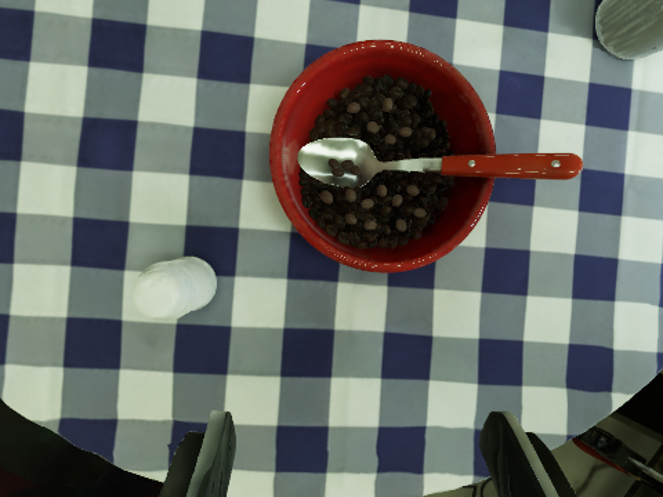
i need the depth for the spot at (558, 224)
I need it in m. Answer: Roughly 0.310 m.
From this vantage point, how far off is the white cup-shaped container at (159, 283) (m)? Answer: It's about 0.200 m away.
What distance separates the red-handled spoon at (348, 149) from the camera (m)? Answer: Maybe 0.271 m.
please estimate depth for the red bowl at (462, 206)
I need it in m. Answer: Maybe 0.257 m.
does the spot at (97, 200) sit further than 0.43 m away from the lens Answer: no
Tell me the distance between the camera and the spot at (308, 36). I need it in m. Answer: Close to 0.284 m.
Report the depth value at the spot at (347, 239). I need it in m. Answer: 0.255 m or so.
